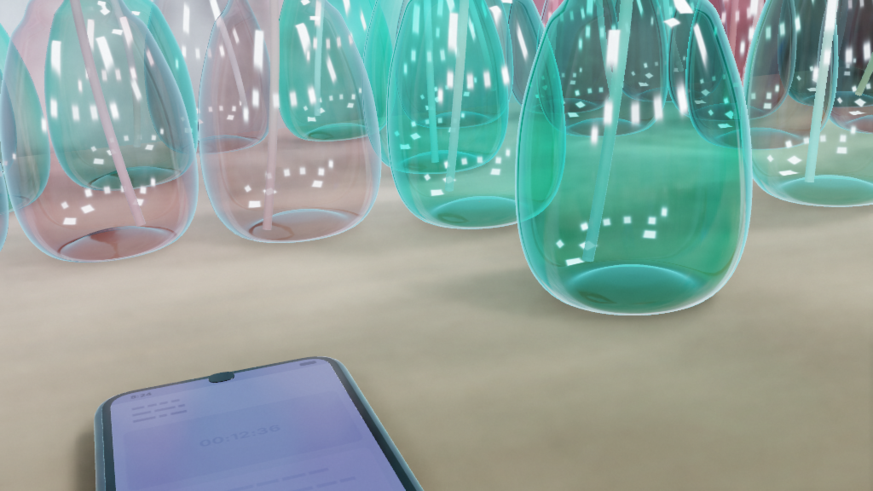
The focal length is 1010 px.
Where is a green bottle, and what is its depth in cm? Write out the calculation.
Position in the image: (619, 106)
Opposite edges: (515, 157), (751, 157)
Span in the image = 751 - 515 = 236 px
Physical span ~ 8.2 cm
Depth = focal length * physical span / span in the image = 1010 * 8.2 / 236 = 35.1 cm
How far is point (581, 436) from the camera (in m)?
0.284
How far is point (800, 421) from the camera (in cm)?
28.4
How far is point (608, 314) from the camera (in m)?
0.368
